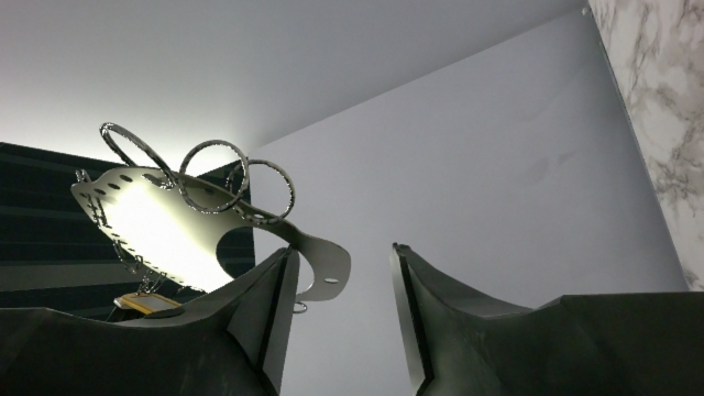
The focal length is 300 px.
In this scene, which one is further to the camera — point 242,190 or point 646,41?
point 646,41

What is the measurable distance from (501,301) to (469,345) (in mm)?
17

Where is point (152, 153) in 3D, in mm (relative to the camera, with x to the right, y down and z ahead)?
(-52, -12, 79)

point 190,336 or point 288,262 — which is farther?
point 288,262

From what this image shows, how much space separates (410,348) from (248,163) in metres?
0.086

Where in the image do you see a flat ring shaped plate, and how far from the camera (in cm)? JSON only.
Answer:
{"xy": [149, 219], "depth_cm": 12.3}

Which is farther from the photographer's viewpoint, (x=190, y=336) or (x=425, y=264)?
(x=425, y=264)

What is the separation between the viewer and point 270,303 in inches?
4.36

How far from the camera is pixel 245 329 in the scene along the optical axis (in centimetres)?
8.7

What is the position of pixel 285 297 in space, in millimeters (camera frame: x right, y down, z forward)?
(-27, 41, 125)

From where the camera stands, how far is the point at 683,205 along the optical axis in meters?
0.370

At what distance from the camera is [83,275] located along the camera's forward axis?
1.413 metres

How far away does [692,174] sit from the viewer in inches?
13.20

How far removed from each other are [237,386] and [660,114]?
52.4cm

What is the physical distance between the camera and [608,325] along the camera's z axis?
0.032 meters

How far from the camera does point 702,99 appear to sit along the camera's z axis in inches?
11.38

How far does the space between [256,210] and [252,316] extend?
3.5cm

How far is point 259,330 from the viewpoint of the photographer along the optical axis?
9.9cm
